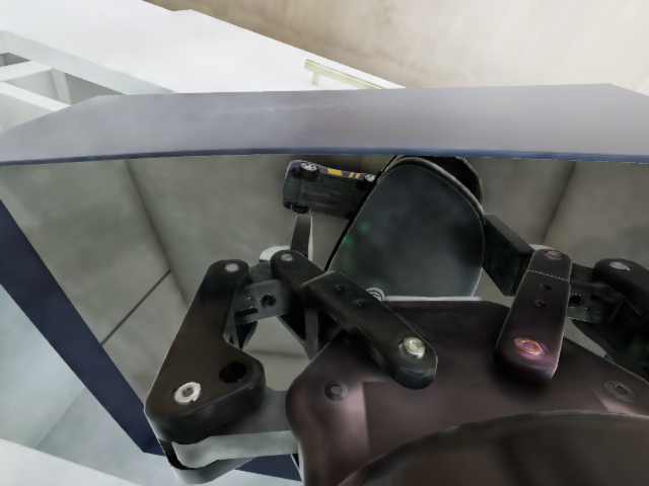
Q: Which is more close to camera, the surface at (x=109, y=371) or the surface at (x=430, y=101)?
A: The surface at (x=430, y=101)
Q: Of the two, the surface at (x=59, y=322) and the surface at (x=629, y=195), which is closest to the camera?
A: The surface at (x=629, y=195)
Q: how far away is the surface at (x=313, y=191) from the camera in this shot
A: 8.1 in
Q: how far away is the surface at (x=465, y=165) from the camera in this shot
A: 6.6 in
Q: How far does the surface at (x=431, y=230) lie from the point of view of this shot?
A: 5.6 in
Q: Measure the surface at (x=465, y=165) to the surface at (x=431, y=230), straight line.
A: 2.0 in
